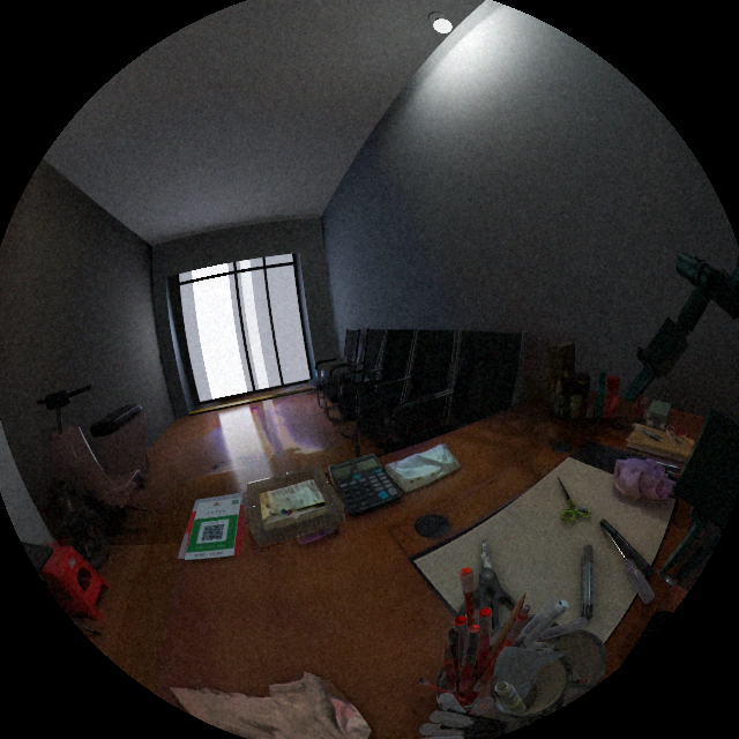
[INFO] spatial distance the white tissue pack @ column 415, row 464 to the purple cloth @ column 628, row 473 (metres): 0.454
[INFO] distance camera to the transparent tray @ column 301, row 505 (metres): 0.493
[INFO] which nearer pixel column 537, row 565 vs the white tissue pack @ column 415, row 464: pixel column 537, row 565
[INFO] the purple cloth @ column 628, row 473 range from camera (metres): 0.303
